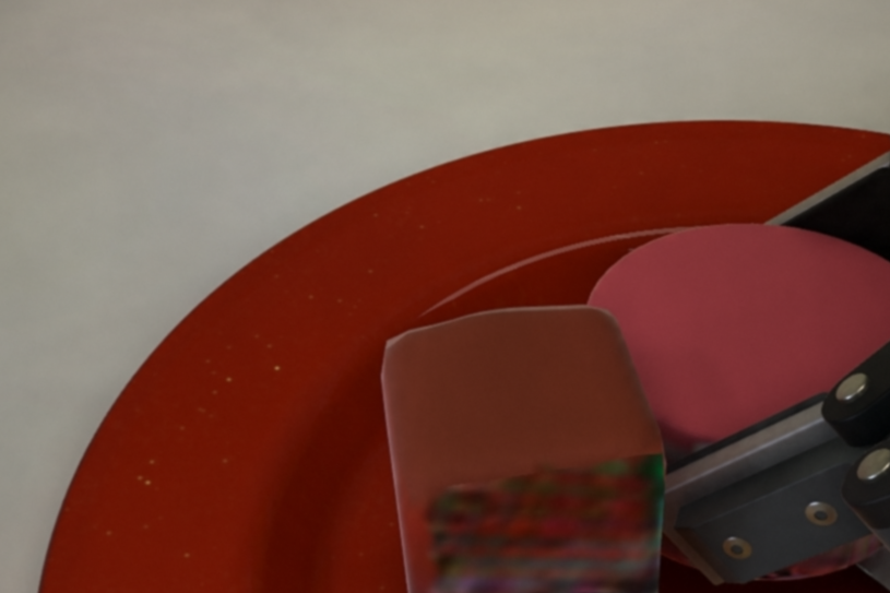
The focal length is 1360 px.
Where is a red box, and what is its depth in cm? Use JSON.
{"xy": [549, 483], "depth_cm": 18.9}
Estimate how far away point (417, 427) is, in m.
0.193
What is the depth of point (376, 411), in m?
0.289
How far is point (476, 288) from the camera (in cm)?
30.5
